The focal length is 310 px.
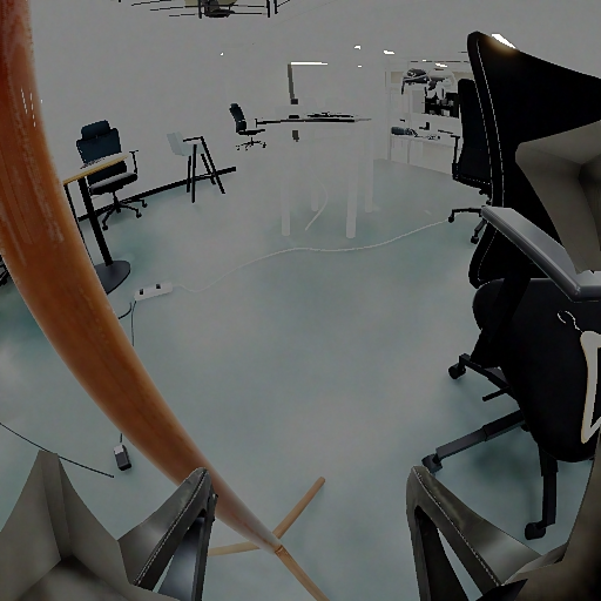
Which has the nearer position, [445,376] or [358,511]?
[358,511]

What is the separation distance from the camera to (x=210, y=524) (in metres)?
0.08

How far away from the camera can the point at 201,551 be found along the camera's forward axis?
72mm

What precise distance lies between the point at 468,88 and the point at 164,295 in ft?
6.64

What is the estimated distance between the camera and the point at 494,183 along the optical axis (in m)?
0.53

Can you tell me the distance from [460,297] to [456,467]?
0.87 meters

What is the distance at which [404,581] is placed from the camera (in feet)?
1.57

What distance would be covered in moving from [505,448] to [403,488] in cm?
35.6

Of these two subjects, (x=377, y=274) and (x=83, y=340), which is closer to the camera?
(x=83, y=340)

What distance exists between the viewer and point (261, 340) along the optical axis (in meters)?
1.21

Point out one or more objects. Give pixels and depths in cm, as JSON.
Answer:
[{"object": "brown wooden coat stand", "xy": [35, 210], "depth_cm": 7.5}, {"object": "light wooden clothes hanger", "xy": [588, 338], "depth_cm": 43.9}]

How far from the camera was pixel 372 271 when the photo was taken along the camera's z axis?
5.189ft

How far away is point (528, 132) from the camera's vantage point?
1.660ft

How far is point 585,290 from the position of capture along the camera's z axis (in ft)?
0.77

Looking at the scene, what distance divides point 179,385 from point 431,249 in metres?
1.57

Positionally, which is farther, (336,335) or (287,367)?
(336,335)

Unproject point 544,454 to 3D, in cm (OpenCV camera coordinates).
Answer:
(62.6, 39.7, 54.4)

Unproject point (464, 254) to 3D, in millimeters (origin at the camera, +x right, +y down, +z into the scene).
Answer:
(1006, -285, 1693)
